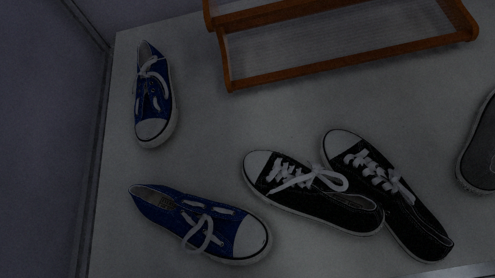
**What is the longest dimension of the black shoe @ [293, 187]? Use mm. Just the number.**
244

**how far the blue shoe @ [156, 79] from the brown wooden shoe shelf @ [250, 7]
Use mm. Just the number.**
261

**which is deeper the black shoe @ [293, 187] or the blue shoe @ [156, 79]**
blue shoe

